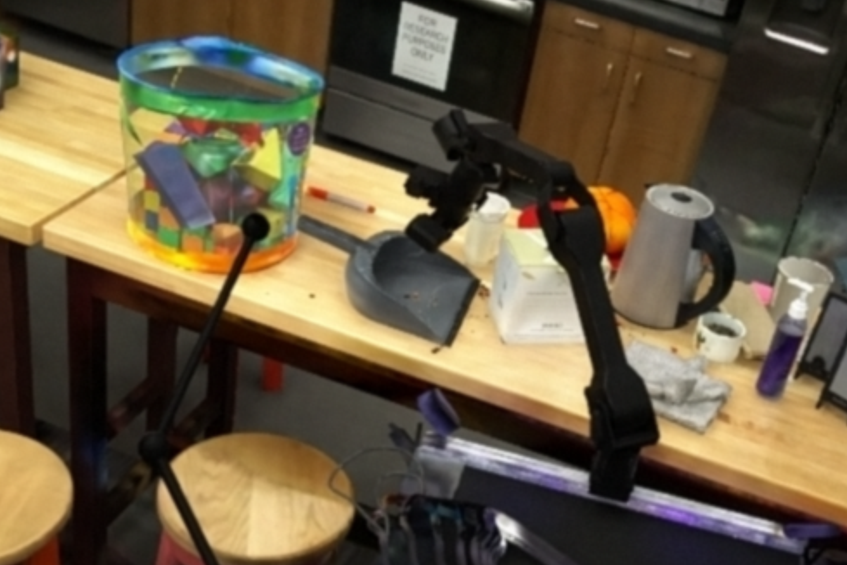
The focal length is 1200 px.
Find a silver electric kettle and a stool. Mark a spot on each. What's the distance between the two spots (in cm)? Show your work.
Silver electric kettle: at (665, 227), depth ≈ 202.2 cm
Stool: at (16, 522), depth ≈ 188.0 cm
Offset across the image ≈ 113.8 cm
Depth offset = 202.2 - 188.0 = 14.2 cm
Total distance = sqrt(offset across the image^2 + depth offset^2) = sqrt(113.8^2 + 14.2^2) = 114.7 cm
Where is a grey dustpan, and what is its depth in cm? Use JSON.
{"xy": [378, 298], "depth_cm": 193.1}
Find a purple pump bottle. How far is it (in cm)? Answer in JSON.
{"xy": [783, 350], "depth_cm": 193.4}
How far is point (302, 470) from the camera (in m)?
2.108
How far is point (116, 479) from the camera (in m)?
2.949
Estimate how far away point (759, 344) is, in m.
2.081
